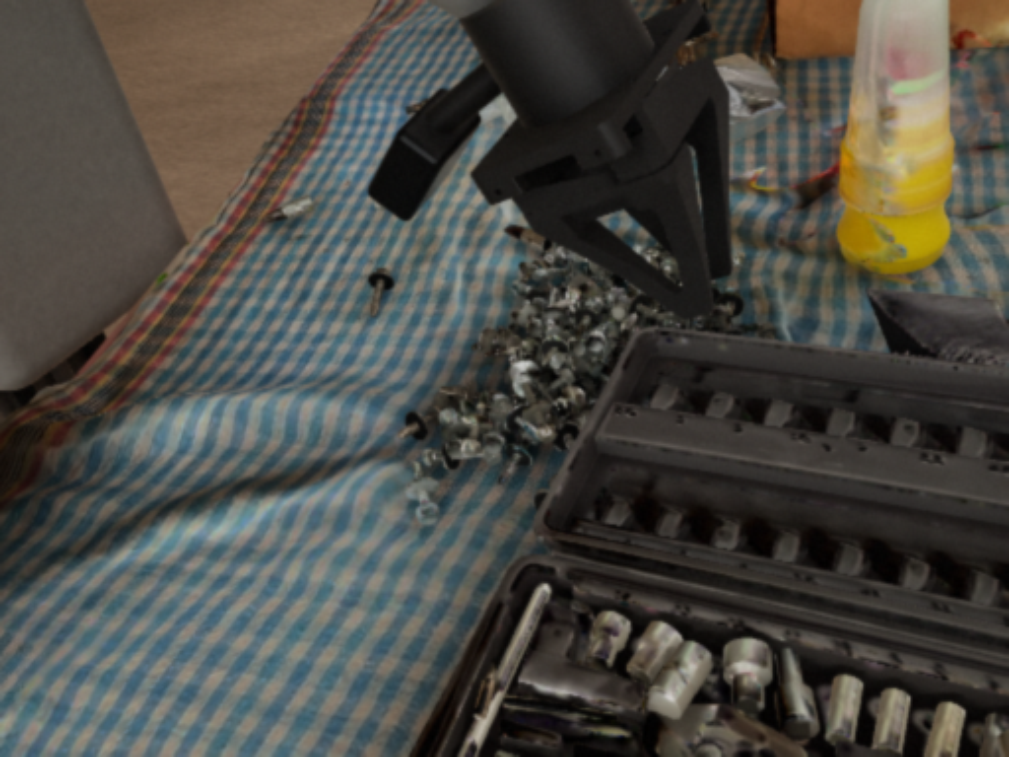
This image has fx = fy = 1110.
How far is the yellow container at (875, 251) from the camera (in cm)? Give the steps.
Physical size: about 5.2 cm
Edge pixels: (837, 239), (949, 237)
Size in the image = sqrt((949 - 837)^2 + (239 - 237)^2) = 112 px
Depth = focal length * physical size / size in the image = 1110 * 5.2 / 112 = 51.5 cm
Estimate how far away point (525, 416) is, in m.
0.479
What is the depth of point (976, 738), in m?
0.338
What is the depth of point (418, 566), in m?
0.452
